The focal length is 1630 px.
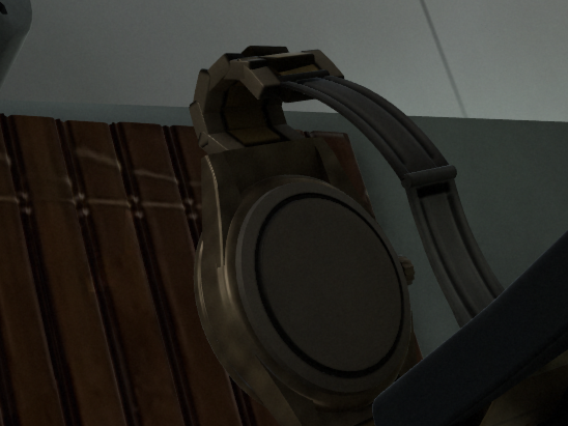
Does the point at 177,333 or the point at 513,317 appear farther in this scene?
the point at 177,333

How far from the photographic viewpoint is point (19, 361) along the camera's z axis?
0.310 meters

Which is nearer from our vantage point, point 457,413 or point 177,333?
point 457,413

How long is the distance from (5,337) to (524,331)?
0.444 feet

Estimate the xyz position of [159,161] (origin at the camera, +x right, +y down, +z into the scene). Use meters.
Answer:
(-0.027, -0.011, 0.353)

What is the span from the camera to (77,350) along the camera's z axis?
317mm

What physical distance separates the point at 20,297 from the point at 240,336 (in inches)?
3.33

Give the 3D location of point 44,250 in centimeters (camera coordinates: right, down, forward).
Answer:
(-4.8, 0.7, 32.7)

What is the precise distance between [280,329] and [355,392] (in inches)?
0.66

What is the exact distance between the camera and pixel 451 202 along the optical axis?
0.244 m

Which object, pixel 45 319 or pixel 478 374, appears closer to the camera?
pixel 478 374

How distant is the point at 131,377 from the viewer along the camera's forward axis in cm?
31.9

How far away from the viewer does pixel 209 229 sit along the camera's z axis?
0.253 meters

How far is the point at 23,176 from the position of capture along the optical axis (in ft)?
1.102

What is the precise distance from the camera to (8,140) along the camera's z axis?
34.0cm

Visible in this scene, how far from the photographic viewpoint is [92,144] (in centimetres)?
34.8

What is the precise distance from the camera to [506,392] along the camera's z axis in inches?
8.98

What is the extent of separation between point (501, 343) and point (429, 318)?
15.4cm

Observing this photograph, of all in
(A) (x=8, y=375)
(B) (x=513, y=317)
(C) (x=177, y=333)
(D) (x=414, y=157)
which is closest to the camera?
(B) (x=513, y=317)

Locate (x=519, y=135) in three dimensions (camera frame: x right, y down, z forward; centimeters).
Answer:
(6.0, -2.0, 41.5)

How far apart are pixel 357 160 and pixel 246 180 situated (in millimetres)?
127

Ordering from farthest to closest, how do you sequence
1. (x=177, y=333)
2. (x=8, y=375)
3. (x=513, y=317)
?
(x=177, y=333) > (x=8, y=375) > (x=513, y=317)

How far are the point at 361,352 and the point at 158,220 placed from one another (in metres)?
0.098
